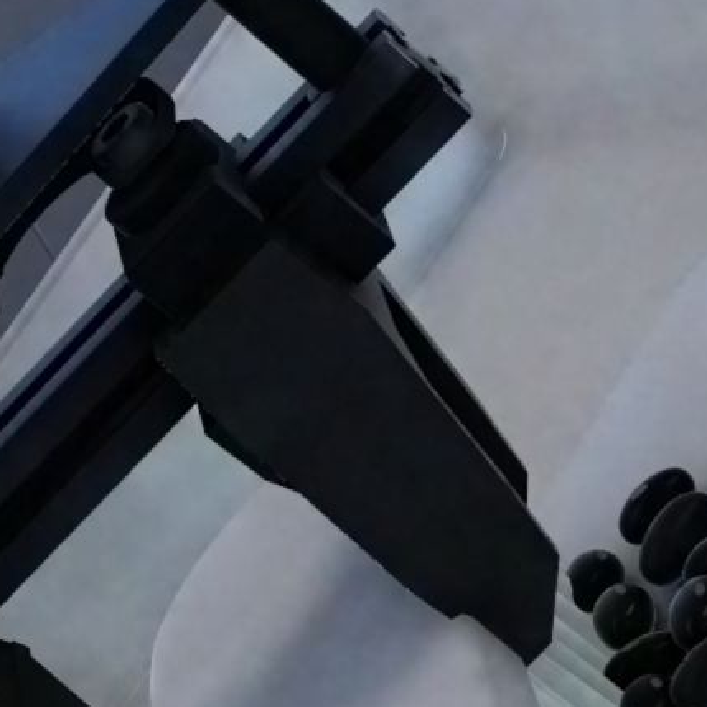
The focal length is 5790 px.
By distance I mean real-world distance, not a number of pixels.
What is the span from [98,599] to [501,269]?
0.185 ft

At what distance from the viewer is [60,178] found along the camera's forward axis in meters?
0.50

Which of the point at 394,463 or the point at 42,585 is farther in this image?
the point at 42,585

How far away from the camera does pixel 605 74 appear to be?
0.62 m

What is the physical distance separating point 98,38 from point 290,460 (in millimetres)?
39

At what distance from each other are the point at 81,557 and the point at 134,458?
0.13 metres

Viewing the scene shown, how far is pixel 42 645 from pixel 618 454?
8.6cm

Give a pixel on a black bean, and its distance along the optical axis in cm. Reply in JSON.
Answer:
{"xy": [699, 689], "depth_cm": 50.9}

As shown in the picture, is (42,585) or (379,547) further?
(42,585)

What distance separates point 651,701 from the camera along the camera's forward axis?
1.683 ft

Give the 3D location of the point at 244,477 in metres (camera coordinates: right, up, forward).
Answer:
(-0.012, -0.014, 0.635)

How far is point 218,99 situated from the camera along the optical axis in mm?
645

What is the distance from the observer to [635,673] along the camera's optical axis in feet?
1.71

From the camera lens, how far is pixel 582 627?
53.4 cm

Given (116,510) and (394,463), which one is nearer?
(394,463)

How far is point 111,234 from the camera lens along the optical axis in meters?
0.64

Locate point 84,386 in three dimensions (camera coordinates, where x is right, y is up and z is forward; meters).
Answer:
(-0.023, -0.003, 0.494)

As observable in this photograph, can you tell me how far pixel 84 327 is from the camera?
0.50 meters
